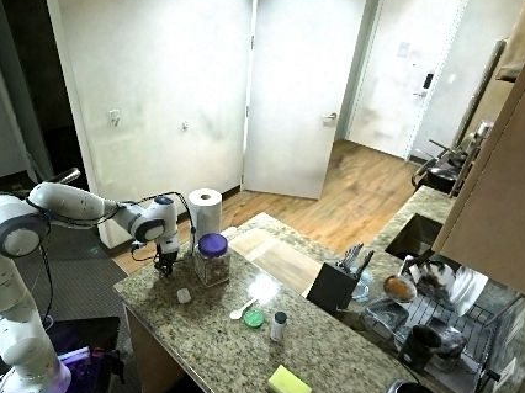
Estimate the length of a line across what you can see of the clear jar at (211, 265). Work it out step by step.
Actual size ≈ 13.7 cm
Opposite edges: (196, 265), (230, 267)
Size in pixels = sqrt((230 - 196)^2 + (267 - 265)^2) = 34 px
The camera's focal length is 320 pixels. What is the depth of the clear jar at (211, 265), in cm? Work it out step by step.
Distance from the camera = focal length * actual size / size in pixels = 320 * 13.7 / 34 = 128.9 cm
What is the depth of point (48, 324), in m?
1.36
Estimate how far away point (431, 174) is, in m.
2.26
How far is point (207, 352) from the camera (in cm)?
105.3
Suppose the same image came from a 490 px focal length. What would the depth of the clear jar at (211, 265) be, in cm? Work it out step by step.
Distance from the camera = focal length * actual size / size in pixels = 490 * 13.7 / 34 = 197.4 cm
